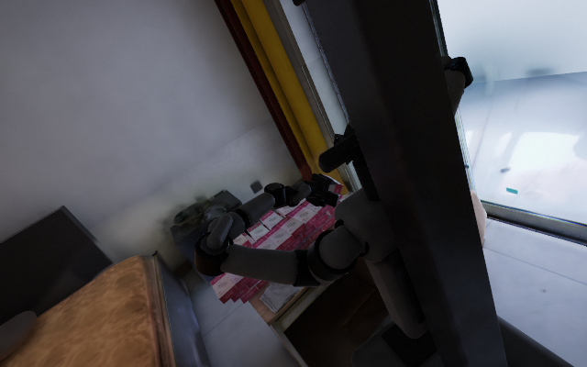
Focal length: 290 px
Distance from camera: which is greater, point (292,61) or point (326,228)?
point (292,61)
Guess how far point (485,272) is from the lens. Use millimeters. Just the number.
526
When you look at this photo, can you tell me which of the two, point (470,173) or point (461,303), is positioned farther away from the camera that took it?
point (470,173)
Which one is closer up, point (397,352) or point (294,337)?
point (397,352)
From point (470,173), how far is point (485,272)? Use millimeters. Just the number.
1133
